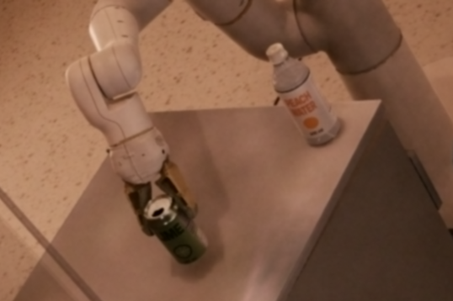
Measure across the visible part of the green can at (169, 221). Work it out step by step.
Real size ≈ 12.8 cm
Edge pixels: (151, 199), (199, 258)
Size in pixels = √((199 - 151)² + (258 - 199)²) = 76 px
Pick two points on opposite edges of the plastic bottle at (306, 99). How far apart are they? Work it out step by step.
Real size ≈ 6.6 cm
Edge pixels: (287, 110), (322, 90)
Size in pixels = √((322 - 287)² + (110 - 90)²) = 40 px
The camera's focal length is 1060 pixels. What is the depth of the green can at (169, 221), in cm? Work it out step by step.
Distance = focal length · real size / size in pixels = 1060 · 12.8 / 76 = 178.5 cm
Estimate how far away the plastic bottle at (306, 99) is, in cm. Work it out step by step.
Distance = focal length · real size / size in pixels = 1060 · 6.6 / 40 = 174.9 cm
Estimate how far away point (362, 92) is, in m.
2.27
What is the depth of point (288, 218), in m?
1.75
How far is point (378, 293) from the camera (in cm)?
183.5
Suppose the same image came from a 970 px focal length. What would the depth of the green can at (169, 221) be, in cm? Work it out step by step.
Distance = focal length · real size / size in pixels = 970 · 12.8 / 76 = 163.4 cm
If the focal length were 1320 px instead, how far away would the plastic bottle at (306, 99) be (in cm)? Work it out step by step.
Distance = focal length · real size / size in pixels = 1320 · 6.6 / 40 = 217.8 cm
